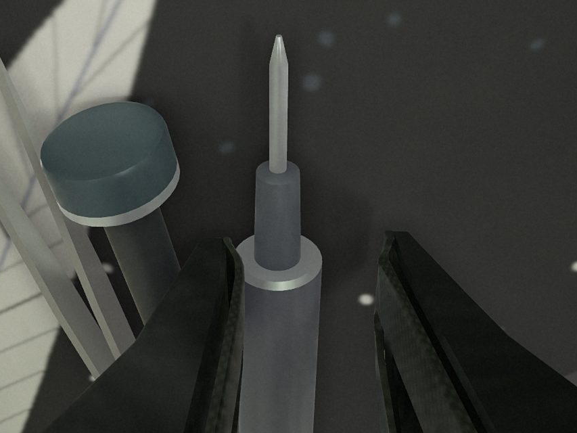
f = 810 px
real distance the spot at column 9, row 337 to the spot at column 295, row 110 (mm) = 69
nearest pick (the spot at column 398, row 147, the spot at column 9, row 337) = spot at column 398, row 147
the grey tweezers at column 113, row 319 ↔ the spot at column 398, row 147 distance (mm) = 55
